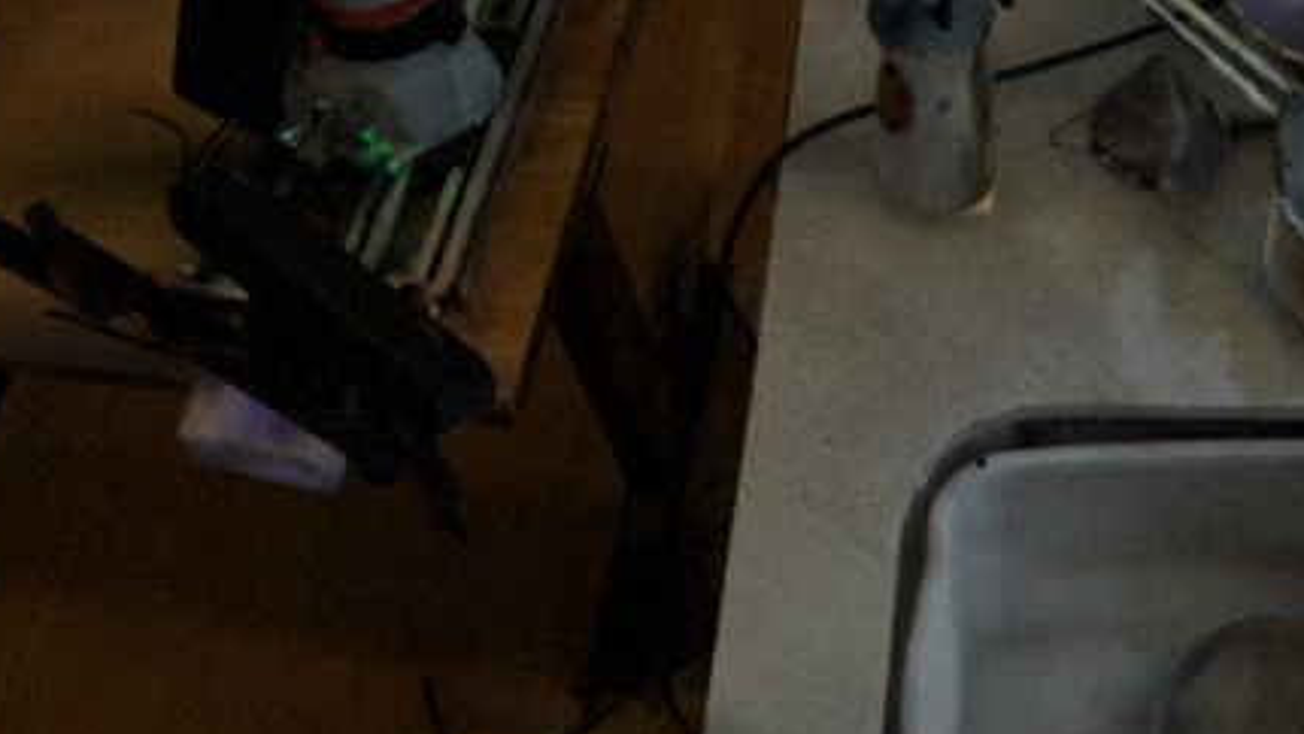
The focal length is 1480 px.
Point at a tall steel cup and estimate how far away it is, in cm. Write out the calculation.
Position in the image: (941, 125)
Edge pixels: (876, 96), (993, 92)
Span in the image = √((993 - 876)² + (96 - 92)²) = 117 px
Actual span ≈ 7.6 cm
Depth = focal length × actual span / span in the image = 1480 × 7.6 / 117 = 96.1 cm
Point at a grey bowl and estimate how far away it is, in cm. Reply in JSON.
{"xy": [1229, 717], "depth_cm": 97.6}
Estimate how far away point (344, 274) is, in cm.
58.7
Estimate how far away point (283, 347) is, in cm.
59.1
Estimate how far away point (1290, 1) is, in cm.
106.2
